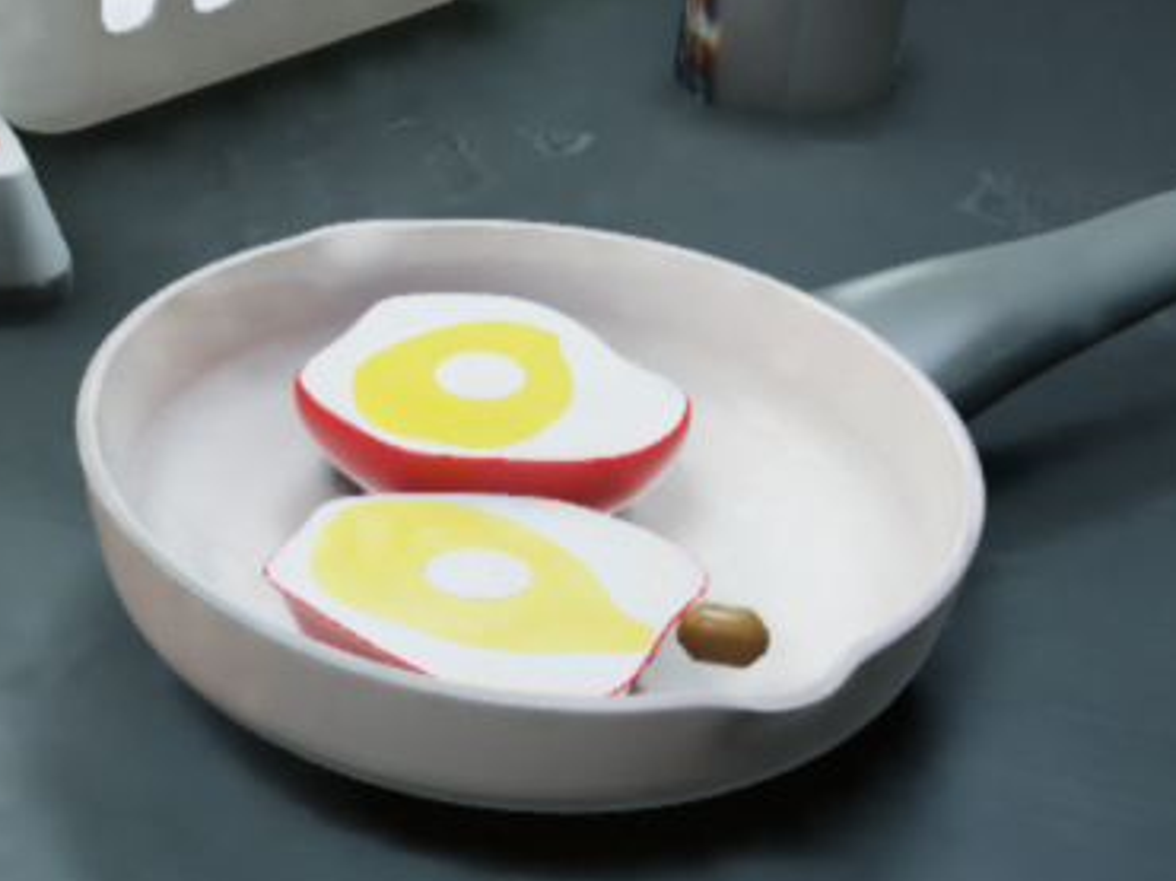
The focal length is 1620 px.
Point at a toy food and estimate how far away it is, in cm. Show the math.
Position in the image: (605, 421)
Endpoints: (295, 383), (689, 416)
Apparent span = sqrt((689 - 295)**2 + (416 - 383)**2) = 395 px
True span ~ 5.6 cm
Distance = focal length * true span / apparent span = 1620 * 5.6 / 395 = 23.0 cm
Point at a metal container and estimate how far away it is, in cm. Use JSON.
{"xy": [786, 46], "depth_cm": 36.3}
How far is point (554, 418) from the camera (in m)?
0.225
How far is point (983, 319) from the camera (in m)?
0.234
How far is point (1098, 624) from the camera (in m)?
0.228
